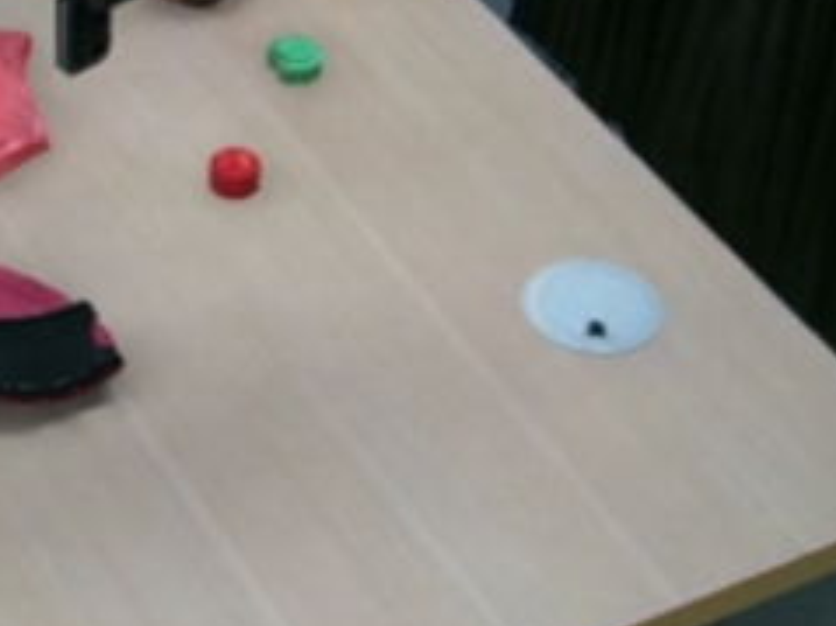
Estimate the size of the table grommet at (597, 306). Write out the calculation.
Physical size ~ 7.0 cm
Edge pixels: (529, 306), (656, 306)
Apparent size = 656 - 529 = 127 px
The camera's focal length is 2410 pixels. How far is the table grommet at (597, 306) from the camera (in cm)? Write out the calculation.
Distance from the camera = focal length * physical size / apparent size = 2410 * 7.0 / 127 = 132.8 cm
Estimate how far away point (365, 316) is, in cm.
128.9
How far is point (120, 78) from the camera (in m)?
1.441
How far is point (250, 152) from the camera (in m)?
1.369
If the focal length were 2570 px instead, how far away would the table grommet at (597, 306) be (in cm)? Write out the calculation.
Distance from the camera = focal length * physical size / apparent size = 2570 * 7.0 / 127 = 141.7 cm
